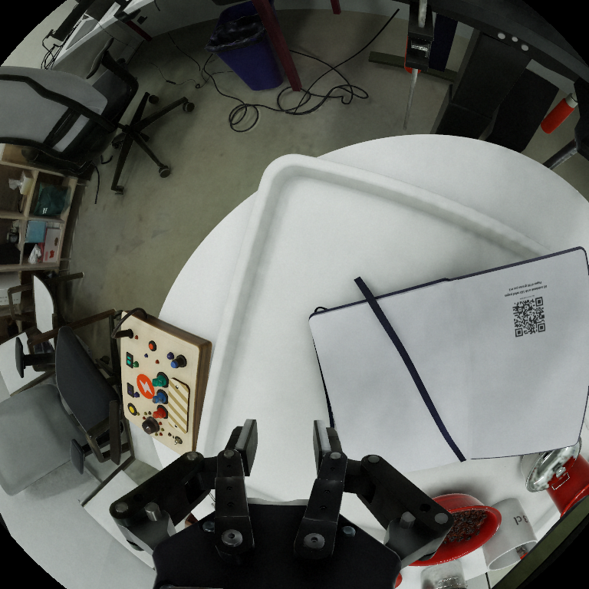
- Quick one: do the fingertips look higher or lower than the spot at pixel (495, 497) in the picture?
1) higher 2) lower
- 1
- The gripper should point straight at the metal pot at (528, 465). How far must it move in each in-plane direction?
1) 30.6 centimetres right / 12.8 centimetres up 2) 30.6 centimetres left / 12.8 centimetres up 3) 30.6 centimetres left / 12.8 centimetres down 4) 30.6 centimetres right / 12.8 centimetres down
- 4
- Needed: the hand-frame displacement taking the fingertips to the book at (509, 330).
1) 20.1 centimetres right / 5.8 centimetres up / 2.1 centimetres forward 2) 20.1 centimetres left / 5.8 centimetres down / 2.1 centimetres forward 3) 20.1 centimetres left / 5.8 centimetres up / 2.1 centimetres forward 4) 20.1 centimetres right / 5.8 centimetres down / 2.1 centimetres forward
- 1
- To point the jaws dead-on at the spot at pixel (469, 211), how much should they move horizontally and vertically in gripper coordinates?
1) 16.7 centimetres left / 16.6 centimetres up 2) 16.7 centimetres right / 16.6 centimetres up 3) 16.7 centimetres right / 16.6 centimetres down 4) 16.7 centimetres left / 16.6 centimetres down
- 2
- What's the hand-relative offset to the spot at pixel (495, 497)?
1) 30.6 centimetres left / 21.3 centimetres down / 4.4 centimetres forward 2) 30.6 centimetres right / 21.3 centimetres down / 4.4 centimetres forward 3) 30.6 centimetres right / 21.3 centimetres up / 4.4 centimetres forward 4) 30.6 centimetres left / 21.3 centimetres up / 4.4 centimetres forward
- 2
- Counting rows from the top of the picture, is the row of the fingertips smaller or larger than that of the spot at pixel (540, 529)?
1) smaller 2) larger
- 1
